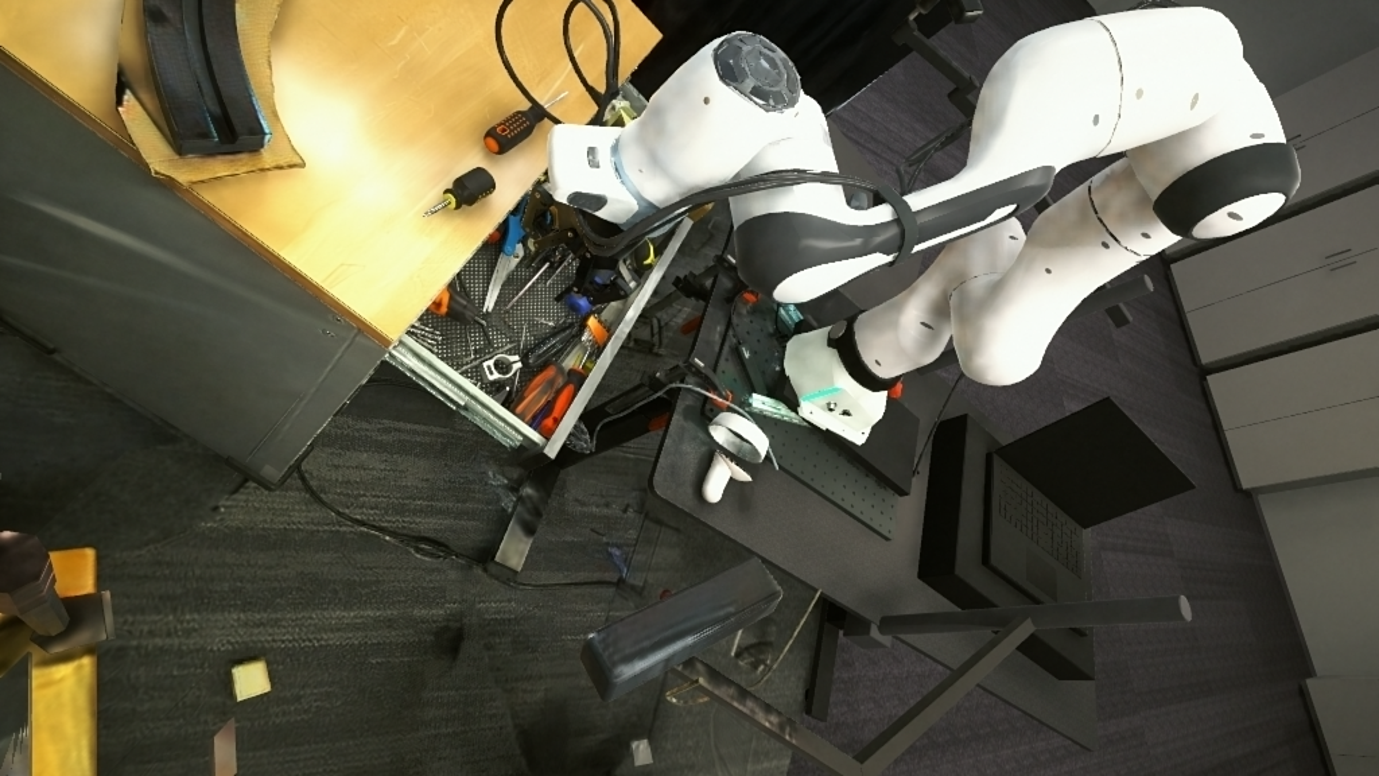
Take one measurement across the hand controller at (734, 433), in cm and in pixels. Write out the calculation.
Real size ≈ 9.2 cm
Endpoints: (713, 419), (766, 454)
Size in the image = √((766 - 713)² + (454 - 419)²) = 64 px
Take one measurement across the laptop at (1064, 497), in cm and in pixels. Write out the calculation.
Real size ≈ 39.5 cm
Endpoints: (991, 572), (1136, 424)
Size in the image = √((1136 - 991)² + (572 - 424)²) = 207 px
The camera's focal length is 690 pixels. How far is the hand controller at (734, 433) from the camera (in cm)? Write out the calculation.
Depth = focal length × real size / size in the image = 690 × 9.2 / 64 = 99.2 cm
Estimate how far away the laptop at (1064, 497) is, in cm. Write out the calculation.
Depth = focal length × real size / size in the image = 690 × 39.5 / 207 = 131.7 cm
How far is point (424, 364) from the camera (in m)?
0.790
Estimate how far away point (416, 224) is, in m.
0.738
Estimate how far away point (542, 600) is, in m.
1.618
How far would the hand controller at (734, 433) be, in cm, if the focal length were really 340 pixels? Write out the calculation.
Depth = focal length × real size / size in the image = 340 × 9.2 / 64 = 48.9 cm
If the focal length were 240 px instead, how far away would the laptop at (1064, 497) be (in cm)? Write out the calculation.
Depth = focal length × real size / size in the image = 240 × 39.5 / 207 = 45.8 cm
